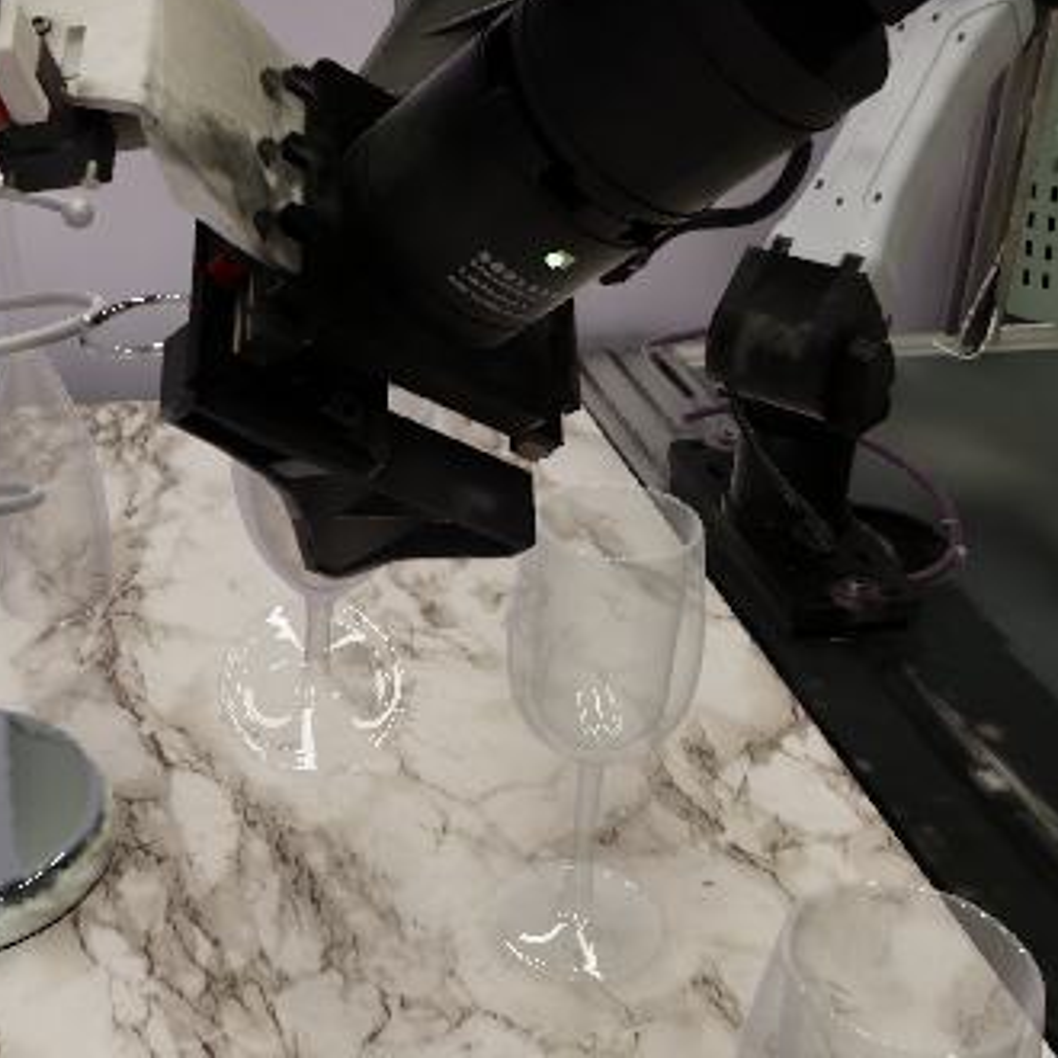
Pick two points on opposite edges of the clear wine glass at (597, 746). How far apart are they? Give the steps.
Real span: about 19.0 cm
Edge pixels: (581, 984), (616, 484)
Span in pixels = sqrt((616 - 581)^2 + (984 - 484)^2) = 501 px
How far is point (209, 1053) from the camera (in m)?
0.590
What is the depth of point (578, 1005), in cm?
61.6
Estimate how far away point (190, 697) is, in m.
0.789
